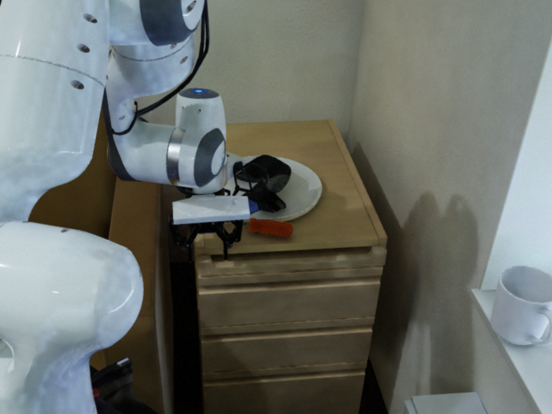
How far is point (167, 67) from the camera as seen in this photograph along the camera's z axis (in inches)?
33.61

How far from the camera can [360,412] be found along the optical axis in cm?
188.0

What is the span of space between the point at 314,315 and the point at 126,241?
0.43 m

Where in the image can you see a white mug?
[517,286]

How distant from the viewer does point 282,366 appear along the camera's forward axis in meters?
1.52

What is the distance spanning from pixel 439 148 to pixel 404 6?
380mm

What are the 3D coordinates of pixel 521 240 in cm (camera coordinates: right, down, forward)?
(40.8, 5.6, 112.3)

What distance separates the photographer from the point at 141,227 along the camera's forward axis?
4.701ft

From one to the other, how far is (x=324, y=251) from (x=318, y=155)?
1.124 feet

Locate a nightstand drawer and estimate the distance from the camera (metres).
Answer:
(250, 404), 1.573 metres

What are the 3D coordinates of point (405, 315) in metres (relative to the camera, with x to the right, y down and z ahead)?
(0.307, 0.260, 1.581)

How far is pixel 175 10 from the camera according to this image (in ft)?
2.21

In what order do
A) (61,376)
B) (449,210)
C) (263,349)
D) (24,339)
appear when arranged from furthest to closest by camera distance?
(263,349)
(449,210)
(61,376)
(24,339)

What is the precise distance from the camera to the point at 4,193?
23.45 inches

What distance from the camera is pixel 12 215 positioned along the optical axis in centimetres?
61.8

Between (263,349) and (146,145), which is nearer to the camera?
(146,145)

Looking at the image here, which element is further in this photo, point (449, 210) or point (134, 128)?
point (449, 210)

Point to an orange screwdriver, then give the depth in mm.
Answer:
(263,228), 1349 mm

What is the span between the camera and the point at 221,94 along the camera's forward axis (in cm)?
193.5

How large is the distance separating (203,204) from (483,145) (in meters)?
0.49
